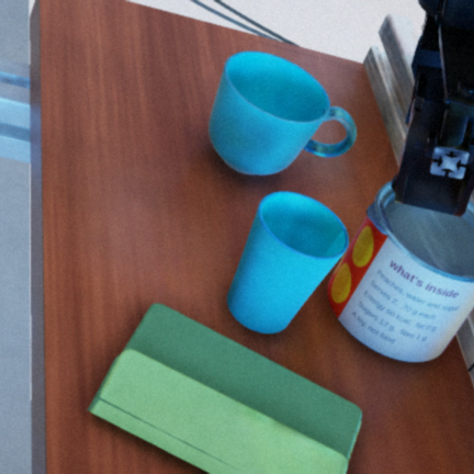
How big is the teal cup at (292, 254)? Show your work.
Actual span ≈ 6.2 cm
Edges: (265, 333), (313, 198)
Span in pixels = √((313 - 265)² + (333 - 198)²) = 143 px
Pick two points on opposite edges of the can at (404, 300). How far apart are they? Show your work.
Actual span ≈ 6.2 cm
Edges: (336, 267), (459, 327)
Span in pixels = √((459 - 336)² + (327 - 267)²) = 137 px
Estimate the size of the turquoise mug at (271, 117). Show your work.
Actual span ≈ 7.2 cm
Edges: (214, 101), (354, 140)
Span in pixels = √((354 - 214)² + (140 - 101)²) = 145 px
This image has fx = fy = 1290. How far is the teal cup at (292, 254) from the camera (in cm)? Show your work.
Depth = focal length · actual span / span in pixels = 1290 · 6.2 / 143 = 55.9 cm
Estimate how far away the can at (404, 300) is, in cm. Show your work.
Depth = focal length · actual span / span in pixels = 1290 · 6.2 / 137 = 58.4 cm
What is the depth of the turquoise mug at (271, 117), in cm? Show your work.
Depth = focal length · actual span / span in pixels = 1290 · 7.2 / 145 = 64.1 cm
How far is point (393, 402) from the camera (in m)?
0.563
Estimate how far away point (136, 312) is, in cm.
54.2
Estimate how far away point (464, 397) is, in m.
0.584
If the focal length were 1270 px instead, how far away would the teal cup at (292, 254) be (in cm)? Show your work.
Depth = focal length · actual span / span in pixels = 1270 · 6.2 / 143 = 55.1 cm
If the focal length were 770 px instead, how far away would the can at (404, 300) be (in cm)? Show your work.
Depth = focal length · actual span / span in pixels = 770 · 6.2 / 137 = 34.8 cm
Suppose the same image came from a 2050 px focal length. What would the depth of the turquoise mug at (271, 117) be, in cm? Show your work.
Depth = focal length · actual span / span in pixels = 2050 · 7.2 / 145 = 101.8 cm
